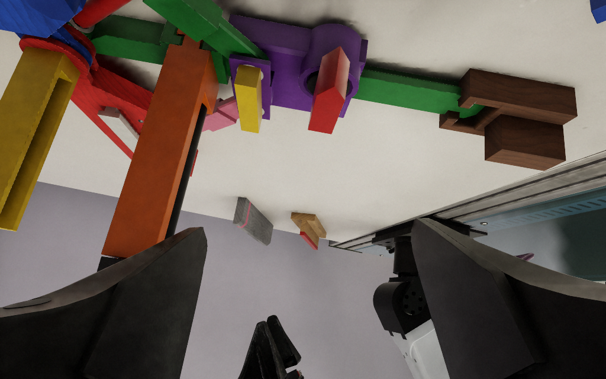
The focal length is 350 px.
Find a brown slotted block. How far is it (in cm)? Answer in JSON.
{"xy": [533, 108], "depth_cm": 20.8}
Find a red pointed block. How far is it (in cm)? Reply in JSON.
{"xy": [326, 109], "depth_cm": 17.9}
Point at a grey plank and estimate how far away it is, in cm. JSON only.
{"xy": [261, 232], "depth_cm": 65.8}
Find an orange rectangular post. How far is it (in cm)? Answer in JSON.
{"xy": [135, 208], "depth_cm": 17.4}
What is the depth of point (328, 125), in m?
0.194
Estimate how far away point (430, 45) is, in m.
0.201
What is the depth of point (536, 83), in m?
0.213
